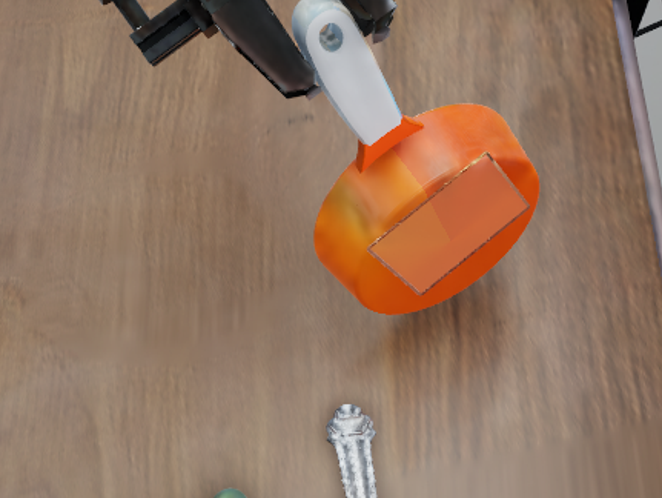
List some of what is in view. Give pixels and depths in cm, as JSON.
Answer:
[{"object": "orange pot", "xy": [430, 209], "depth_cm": 38.5}]

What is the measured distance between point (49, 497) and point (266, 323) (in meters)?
0.116

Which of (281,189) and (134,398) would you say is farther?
(281,189)

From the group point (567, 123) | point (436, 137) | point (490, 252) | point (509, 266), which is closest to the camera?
point (436, 137)

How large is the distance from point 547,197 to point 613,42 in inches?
4.02

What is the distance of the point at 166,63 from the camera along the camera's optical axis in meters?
0.539

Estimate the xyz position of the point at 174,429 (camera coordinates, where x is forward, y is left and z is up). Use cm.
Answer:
(44.6, 6.6, -7.6)

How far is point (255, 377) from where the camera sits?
0.458 metres

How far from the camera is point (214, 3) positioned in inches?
12.56

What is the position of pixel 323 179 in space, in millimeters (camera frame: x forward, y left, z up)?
(506, 4, 33)

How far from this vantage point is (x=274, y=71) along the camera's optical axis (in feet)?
1.056

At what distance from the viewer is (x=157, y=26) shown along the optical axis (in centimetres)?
32.9

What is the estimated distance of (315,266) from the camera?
1.586ft

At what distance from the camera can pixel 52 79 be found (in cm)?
53.4

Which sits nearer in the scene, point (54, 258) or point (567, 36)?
point (54, 258)

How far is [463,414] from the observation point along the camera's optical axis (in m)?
0.450

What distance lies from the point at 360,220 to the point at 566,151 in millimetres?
169

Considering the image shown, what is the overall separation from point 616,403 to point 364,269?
13.7 cm
